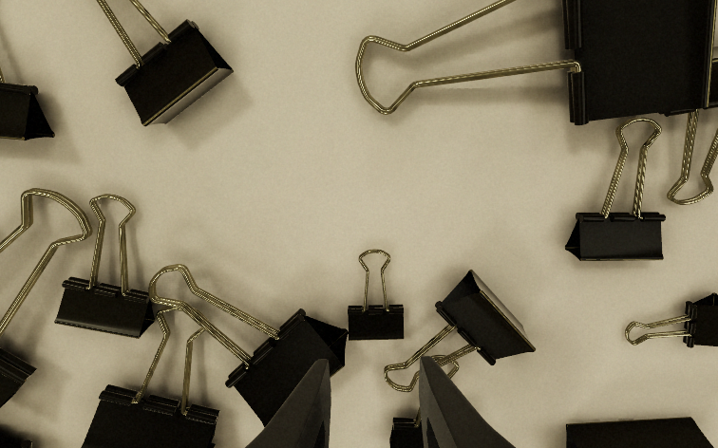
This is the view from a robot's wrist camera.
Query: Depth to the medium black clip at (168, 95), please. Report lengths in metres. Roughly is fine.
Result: Looks like 0.10 m.
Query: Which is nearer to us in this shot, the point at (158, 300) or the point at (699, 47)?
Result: the point at (699, 47)
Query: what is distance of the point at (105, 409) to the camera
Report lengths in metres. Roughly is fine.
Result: It's roughly 0.15 m from the lens.
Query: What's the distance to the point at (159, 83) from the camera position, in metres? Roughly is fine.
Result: Depth: 0.10 m.
